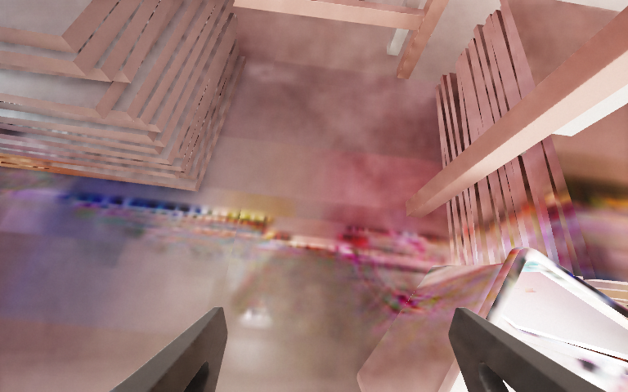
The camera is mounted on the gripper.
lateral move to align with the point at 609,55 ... 26 cm right
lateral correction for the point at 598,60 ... right
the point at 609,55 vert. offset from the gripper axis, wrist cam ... 11 cm up
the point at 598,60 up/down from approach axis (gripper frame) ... 10 cm up
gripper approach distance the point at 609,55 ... 19 cm
